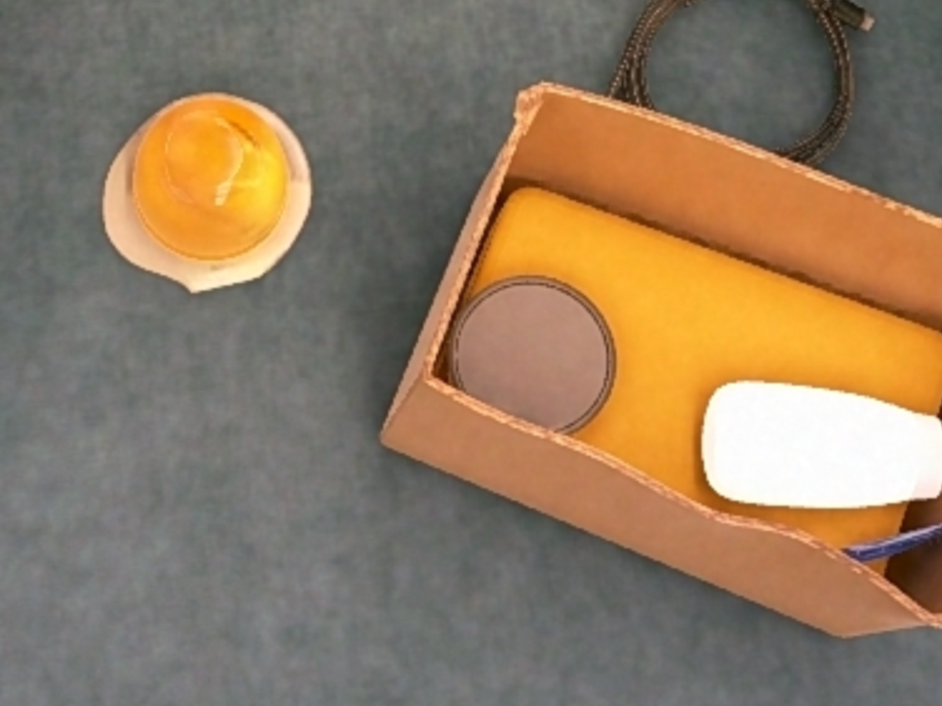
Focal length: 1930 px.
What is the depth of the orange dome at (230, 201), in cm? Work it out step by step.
Actual span ≈ 9.3 cm
Endpoints: (122, 147), (297, 235)
Span in the image = √((297 − 122)² + (235 − 147)²) = 196 px
Distance = focal length × actual span / span in the image = 1930 × 9.3 / 196 = 91.6 cm
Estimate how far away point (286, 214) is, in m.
0.908
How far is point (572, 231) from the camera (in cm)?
84.0
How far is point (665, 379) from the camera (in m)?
0.825
